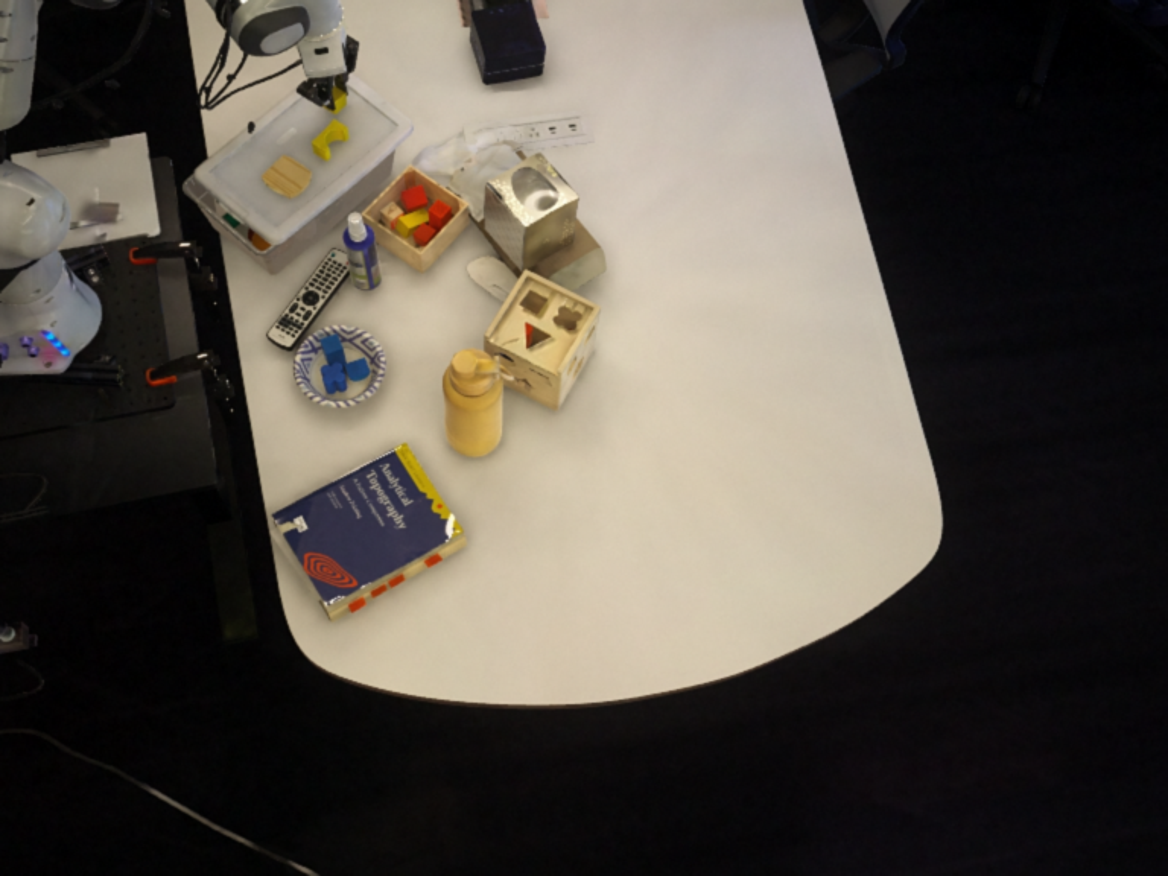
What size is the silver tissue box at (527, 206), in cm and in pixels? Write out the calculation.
True size ≈ 16.7 cm
Edges: (506, 170), (555, 252)
Apparent size = sqrt((555 - 506)^2 + (252 - 170)^2) = 96 px
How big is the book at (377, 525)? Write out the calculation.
True size ≈ 23.8 cm
Edges: (303, 568), (437, 491)
Apparent size = sqrt((437 - 303)^2 + (568 - 491)^2) = 155 px
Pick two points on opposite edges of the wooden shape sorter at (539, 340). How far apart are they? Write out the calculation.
True size ≈ 19.4 cm
Edges: (514, 390), (565, 289)
Apparent size = sqrt((565 - 514)^2 + (390 - 289)^2) = 113 px
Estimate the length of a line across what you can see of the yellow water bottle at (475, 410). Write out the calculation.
True size ≈ 8.8 cm
Edges: (444, 410), (501, 410)
Apparent size = 501 - 444 = 57 px
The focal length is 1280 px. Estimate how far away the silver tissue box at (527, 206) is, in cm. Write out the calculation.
Distance = focal length * true size / apparent size = 1280 * 16.7 / 96 = 222.7 cm
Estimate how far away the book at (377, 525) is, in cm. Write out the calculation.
Distance = focal length * true size / apparent size = 1280 * 23.8 / 155 = 196.5 cm
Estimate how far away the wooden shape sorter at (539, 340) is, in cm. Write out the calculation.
Distance = focal length * true size / apparent size = 1280 * 19.4 / 113 = 219.8 cm
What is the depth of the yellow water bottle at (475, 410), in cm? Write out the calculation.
Distance = focal length * true size / apparent size = 1280 * 8.8 / 57 = 197.6 cm
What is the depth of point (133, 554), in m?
2.745
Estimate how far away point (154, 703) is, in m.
2.624
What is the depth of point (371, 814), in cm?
256.8
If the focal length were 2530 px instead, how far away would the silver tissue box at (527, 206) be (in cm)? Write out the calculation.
Distance = focal length * true size / apparent size = 2530 * 16.7 / 96 = 440.1 cm
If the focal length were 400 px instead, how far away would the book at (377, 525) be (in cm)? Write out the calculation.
Distance = focal length * true size / apparent size = 400 * 23.8 / 155 = 61.4 cm
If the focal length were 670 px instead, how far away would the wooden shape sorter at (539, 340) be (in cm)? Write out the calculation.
Distance = focal length * true size / apparent size = 670 * 19.4 / 113 = 115.0 cm
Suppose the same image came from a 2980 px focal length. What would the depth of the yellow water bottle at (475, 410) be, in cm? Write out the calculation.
Distance = focal length * true size / apparent size = 2980 * 8.8 / 57 = 460.1 cm
